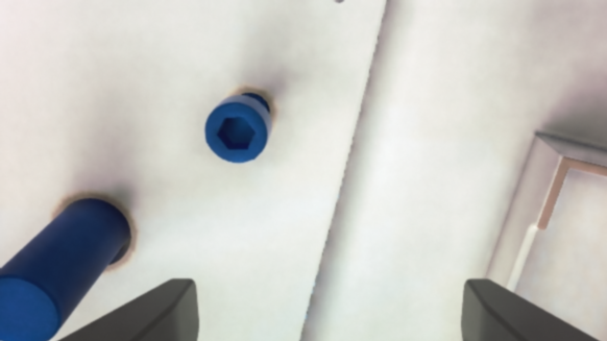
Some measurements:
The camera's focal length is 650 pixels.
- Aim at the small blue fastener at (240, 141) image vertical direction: Up.
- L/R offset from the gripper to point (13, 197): 3 inches left.
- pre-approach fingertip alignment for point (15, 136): 3 inches left, then 1 inch up.
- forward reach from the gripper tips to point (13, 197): 2 inches.
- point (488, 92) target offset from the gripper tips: 1 inch right, then 1 inch up, then 2 inches forward.
